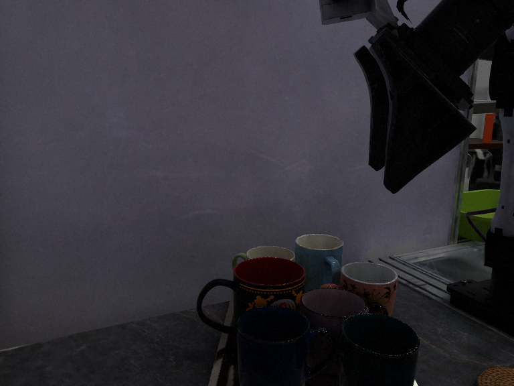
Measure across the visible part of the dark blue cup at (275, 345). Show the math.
Physical size ≈ 11.9 cm
Endpoints: (237, 345), (335, 345)
Size in the image = 335 - 237 = 98 px
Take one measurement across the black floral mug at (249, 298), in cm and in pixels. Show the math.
Physical size ≈ 16.0 cm
Endpoints: (207, 324), (302, 267)
Size in the image = √((302 - 207)² + (324 - 267)²) = 111 px
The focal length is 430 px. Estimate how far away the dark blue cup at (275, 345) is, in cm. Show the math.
Distance = focal length · physical size / size in the image = 430 · 11.9 / 98 = 52.2 cm
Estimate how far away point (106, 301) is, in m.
0.727
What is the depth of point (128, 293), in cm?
74.2
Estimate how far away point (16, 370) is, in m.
0.567
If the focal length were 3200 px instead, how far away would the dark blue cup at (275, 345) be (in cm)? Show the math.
Distance = focal length · physical size / size in the image = 3200 · 11.9 / 98 = 388.6 cm
